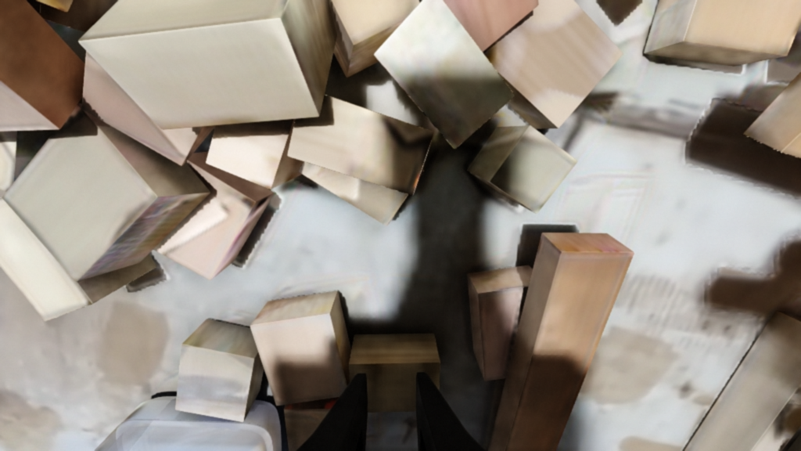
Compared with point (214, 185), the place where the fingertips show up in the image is lower.
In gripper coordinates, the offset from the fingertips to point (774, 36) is 0.10 m to the right, 0.10 m up and 0.01 m forward.
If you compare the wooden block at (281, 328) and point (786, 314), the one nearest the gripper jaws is the wooden block at (281, 328).
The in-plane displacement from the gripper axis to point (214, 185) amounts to 0.05 m to the left and 0.06 m up.
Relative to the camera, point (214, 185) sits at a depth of 0.09 m.
